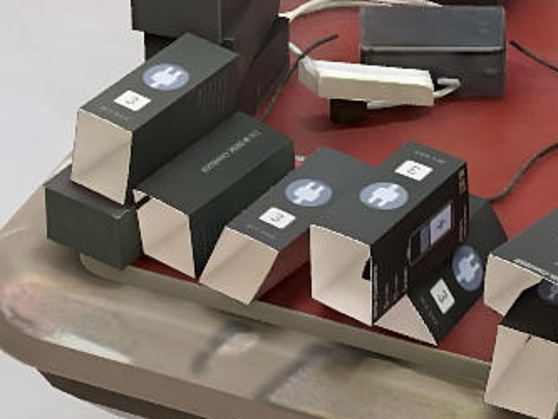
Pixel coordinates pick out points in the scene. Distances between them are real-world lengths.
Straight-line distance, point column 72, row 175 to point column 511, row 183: 0.5 meters.
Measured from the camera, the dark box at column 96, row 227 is 4.1 meters away.
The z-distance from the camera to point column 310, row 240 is 3.9 meters.
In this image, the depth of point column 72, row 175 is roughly 4.1 meters.
